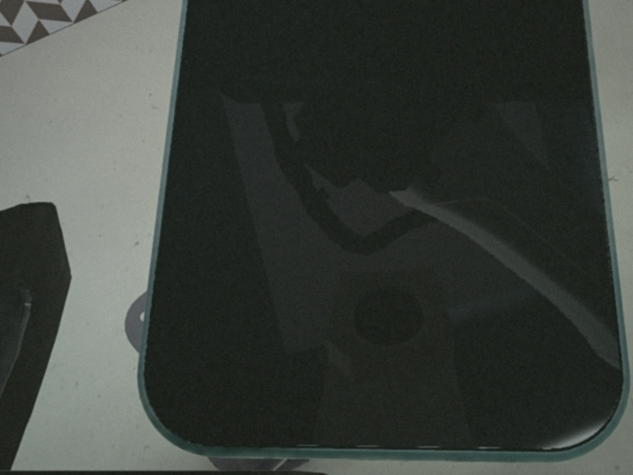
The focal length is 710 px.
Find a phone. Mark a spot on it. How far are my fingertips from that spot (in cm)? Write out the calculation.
Where the fingertips would meet: at (364, 241), depth ≈ 11.1 cm
Phone: at (381, 167), depth ≈ 11.2 cm
Ahead = object depth - fingertip depth = 11.2 - 11.1 = 0.1 cm
Right of the fingertips ≈ 0.3 cm
Down from the fingertips ≈ -1.2 cm
Straight-line distance = √(ahead² + right² + down²) = √(0.1² + 0.3² + (-1.2)²) = 1.2 cm
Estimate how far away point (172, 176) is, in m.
0.113
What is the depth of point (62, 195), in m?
0.473
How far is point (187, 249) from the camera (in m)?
0.109
